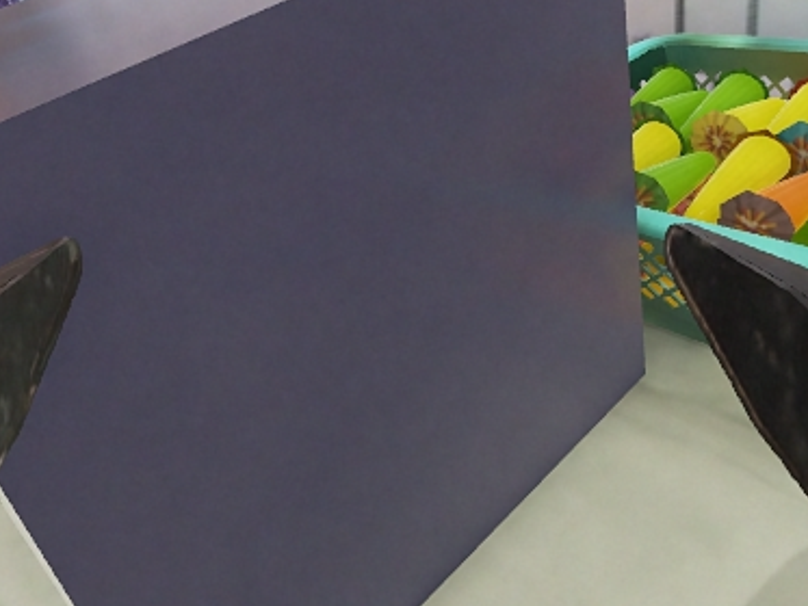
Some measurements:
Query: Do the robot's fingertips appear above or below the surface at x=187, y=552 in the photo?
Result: Above
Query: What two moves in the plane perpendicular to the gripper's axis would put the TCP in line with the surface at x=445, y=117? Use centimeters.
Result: Right 3.0 centimeters, then down 1.7 centimeters
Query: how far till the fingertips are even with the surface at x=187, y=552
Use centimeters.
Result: About 2.7 centimeters
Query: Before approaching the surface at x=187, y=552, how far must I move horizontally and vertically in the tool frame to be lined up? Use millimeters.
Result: Left 46 millimeters, then down 121 millimeters
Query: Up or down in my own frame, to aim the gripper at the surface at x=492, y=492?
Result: Down
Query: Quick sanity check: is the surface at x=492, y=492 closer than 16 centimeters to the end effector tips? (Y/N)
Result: N
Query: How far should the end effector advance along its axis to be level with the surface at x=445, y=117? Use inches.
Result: About 4.4 inches
